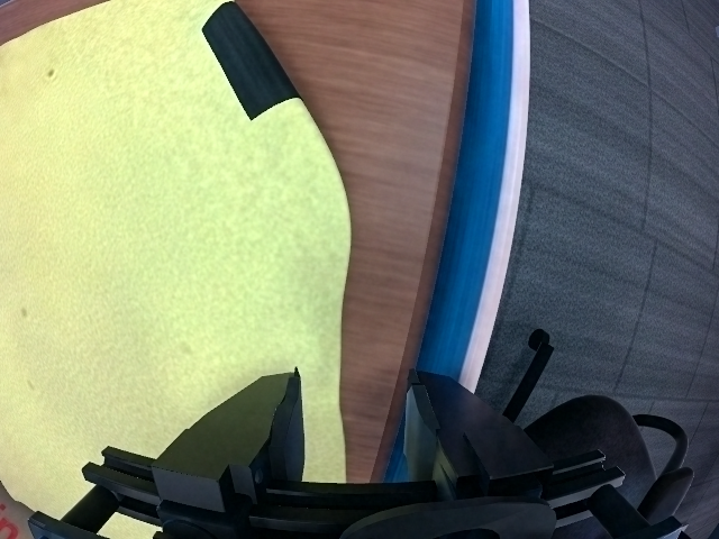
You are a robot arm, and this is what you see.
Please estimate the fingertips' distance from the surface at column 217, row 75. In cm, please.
10.7 centimetres
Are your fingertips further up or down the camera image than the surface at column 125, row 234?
down
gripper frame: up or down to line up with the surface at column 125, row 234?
up
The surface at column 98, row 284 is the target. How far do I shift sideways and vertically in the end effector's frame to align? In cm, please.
left 9.4 centimetres / up 3.0 centimetres
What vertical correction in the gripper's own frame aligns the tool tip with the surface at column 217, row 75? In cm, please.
up 9.7 centimetres
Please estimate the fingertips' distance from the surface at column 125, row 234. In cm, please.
9.4 centimetres
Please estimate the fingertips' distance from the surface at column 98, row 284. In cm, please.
10.0 centimetres
